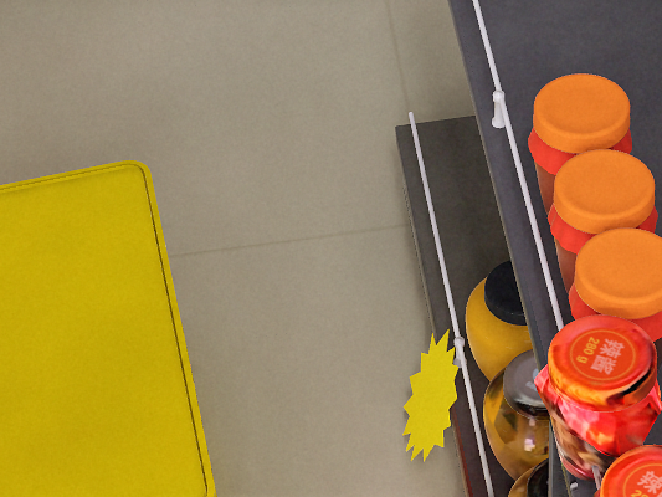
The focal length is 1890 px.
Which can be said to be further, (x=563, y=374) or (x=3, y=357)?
(x=3, y=357)

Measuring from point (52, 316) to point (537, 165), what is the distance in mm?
568

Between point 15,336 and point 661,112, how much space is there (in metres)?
0.703

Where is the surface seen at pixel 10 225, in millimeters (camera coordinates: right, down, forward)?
(-355, -25, 2091)

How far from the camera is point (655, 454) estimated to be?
1.431 metres

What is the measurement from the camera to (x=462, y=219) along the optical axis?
2.301 meters

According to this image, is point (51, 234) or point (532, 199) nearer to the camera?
point (532, 199)

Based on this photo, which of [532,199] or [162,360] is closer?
[532,199]

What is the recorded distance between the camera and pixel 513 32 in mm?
1972

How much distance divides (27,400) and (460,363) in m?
0.506

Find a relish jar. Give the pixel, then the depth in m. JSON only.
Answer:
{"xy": [580, 379], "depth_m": 1.486}

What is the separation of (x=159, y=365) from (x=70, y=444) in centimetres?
12.7

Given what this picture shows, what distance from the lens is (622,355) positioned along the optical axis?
1.499 m

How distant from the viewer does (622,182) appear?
1.628 metres

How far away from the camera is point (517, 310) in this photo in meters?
2.013

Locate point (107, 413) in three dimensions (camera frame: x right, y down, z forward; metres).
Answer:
(-0.225, 0.165, 1.900)

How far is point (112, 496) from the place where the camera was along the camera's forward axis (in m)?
1.830

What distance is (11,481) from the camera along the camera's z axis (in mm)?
1851
